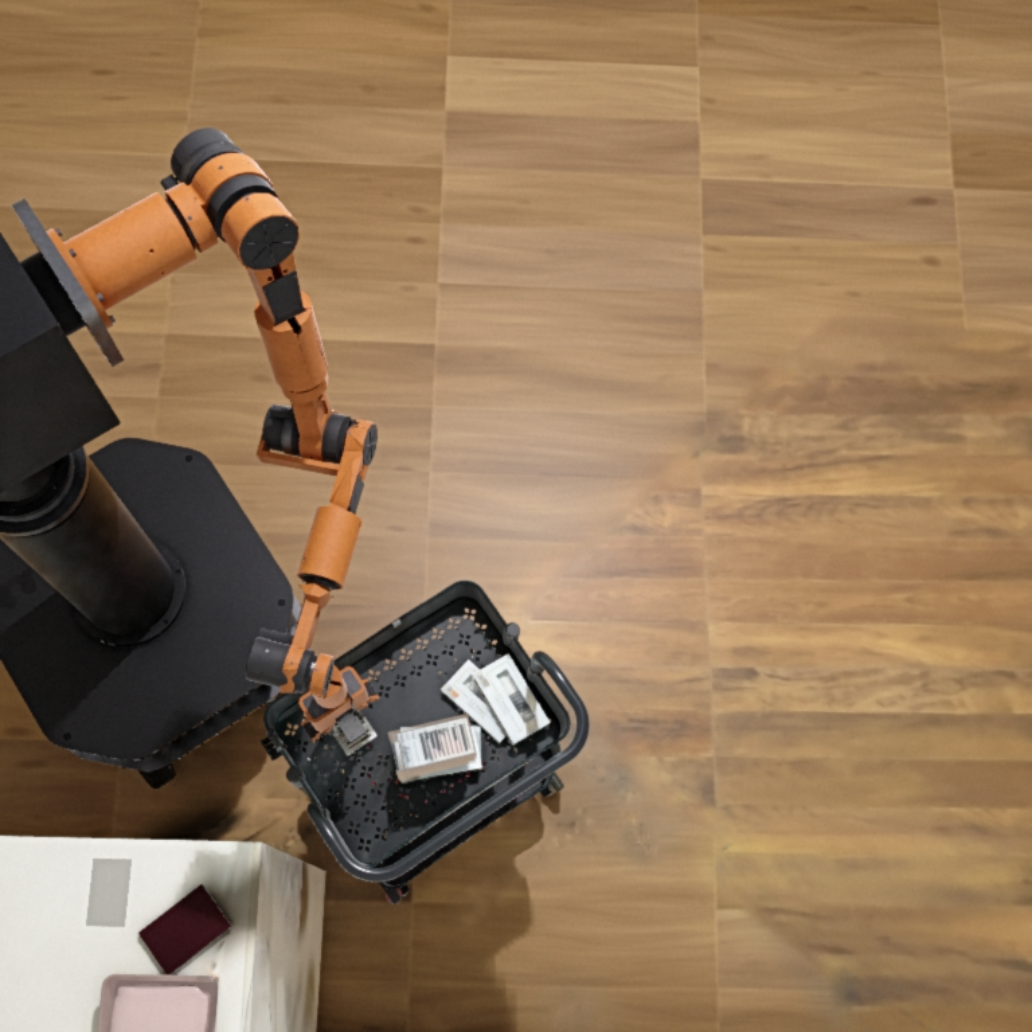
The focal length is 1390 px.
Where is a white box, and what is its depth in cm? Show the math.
Pixel: (518, 698)
Opposite edges: (489, 665), (531, 734)
Size in the image = √((531 - 489)² + (734 - 665)²) = 81 px
Physical size ≈ 11.9 cm
Distance = focal length × physical size / size in the image = 1390 × 11.9 / 81 = 204.2 cm
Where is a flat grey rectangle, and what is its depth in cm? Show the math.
Pixel: (112, 900)
Opposite edges: (105, 927), (112, 858)
Size in the image = √((112 - 105)² + (927 - 858)²) = 69 px
Physical size ≈ 9.1 cm
Distance = focal length × physical size / size in the image = 1390 × 9.1 / 69 = 183.3 cm
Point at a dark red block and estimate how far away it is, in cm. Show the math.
Pixel: (196, 929)
Opposite edges: (153, 954), (217, 904)
Size in the image = √((217 - 153)² + (954 - 904)²) = 81 px
Physical size ≈ 10.5 cm
Distance = focal length × physical size / size in the image = 1390 × 10.5 / 81 = 180.2 cm
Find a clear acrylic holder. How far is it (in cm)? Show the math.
Pixel: (427, 747)
Opposite edges: (393, 756), (472, 737)
Size in the image = √((472 - 393)² + (756 - 737)²) = 81 px
Physical size ≈ 11.1 cm
Distance = focal length × physical size / size in the image = 1390 × 11.1 / 81 = 190.5 cm
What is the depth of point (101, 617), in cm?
219.9
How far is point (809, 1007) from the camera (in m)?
2.576
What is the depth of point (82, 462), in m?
1.776
